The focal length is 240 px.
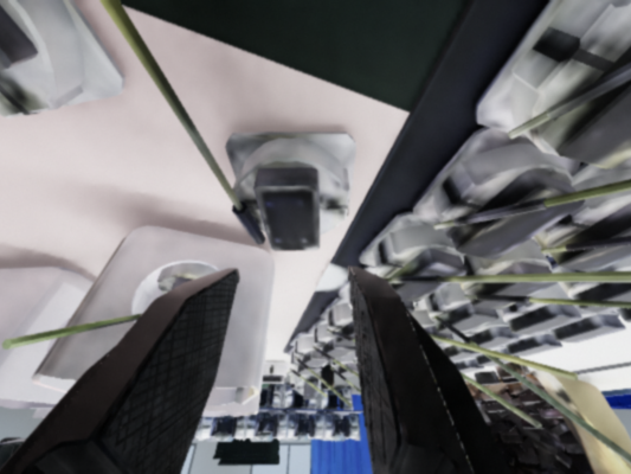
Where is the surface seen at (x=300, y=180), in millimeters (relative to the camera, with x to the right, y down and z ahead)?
(-5, -19, 80)

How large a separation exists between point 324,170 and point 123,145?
8.3 centimetres

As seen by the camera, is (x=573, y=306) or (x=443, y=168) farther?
(x=573, y=306)

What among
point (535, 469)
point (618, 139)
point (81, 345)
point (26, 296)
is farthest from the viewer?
point (535, 469)

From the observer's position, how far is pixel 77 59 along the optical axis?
71mm

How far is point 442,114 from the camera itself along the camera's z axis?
8.4cm

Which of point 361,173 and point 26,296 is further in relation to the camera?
point 26,296

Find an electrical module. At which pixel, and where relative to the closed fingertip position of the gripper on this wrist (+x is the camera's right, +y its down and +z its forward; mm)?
[502,212], offset (69, -23, -8)

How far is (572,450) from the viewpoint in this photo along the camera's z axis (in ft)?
1.40

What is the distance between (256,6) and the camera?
0.220ft

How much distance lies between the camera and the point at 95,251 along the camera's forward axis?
15.8 cm

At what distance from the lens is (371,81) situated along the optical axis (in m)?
0.08

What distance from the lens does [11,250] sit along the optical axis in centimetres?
15.9

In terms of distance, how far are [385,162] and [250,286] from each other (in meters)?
0.09

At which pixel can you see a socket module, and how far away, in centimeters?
[352,426], 53.9 centimeters

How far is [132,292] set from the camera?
10.4 cm

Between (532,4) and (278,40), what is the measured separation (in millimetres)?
69

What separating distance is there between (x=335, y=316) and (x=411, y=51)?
172 mm

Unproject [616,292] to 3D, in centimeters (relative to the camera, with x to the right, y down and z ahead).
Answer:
(17.0, 3.1, 13.3)
